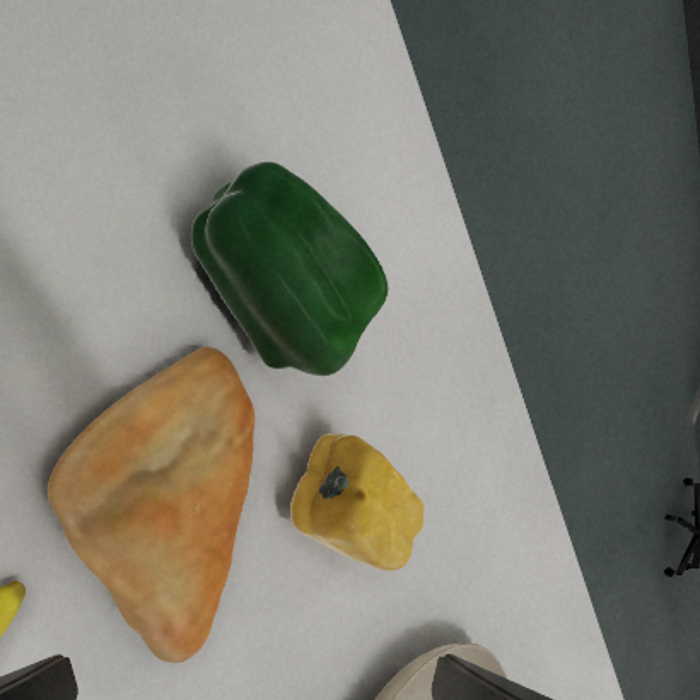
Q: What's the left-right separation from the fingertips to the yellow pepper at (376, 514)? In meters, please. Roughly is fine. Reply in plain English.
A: Laterally, the yellow pepper at (376, 514) lies away from the gripper tips by 0.06 meters right.
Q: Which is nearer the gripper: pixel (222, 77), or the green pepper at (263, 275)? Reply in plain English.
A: Considering pixel (222, 77) and the green pepper at (263, 275), the one nearest the gripper tips turns out to be the green pepper at (263, 275).
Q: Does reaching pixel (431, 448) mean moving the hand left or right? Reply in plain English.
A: Relative to the end effector, pixel (431, 448) falls on the right.
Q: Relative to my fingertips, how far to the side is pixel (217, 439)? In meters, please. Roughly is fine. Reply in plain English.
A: To be in line with pixel (217, 439), the fingertips should slide 0.02 meters left.
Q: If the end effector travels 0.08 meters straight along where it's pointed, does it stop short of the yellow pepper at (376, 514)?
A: yes
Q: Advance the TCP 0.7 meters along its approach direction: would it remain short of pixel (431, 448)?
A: no
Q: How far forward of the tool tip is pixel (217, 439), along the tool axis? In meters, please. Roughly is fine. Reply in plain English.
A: The fingertips would come level with pixel (217, 439) after a forward move of 0.15 meters.
